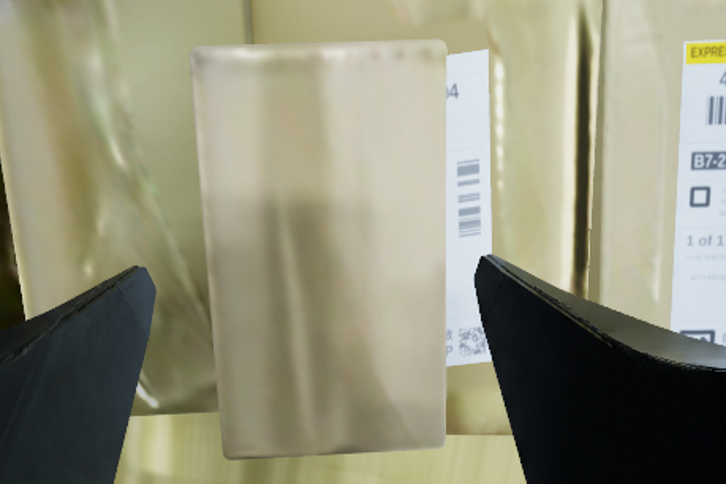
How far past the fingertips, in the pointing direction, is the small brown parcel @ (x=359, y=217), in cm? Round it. 3
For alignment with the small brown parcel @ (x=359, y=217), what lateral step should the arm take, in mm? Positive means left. -14
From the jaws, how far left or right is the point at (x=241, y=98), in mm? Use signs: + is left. 21
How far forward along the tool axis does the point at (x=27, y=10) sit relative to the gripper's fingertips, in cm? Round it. 12
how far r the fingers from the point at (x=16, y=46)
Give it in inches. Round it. 6
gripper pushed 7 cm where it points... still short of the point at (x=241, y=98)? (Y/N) N.
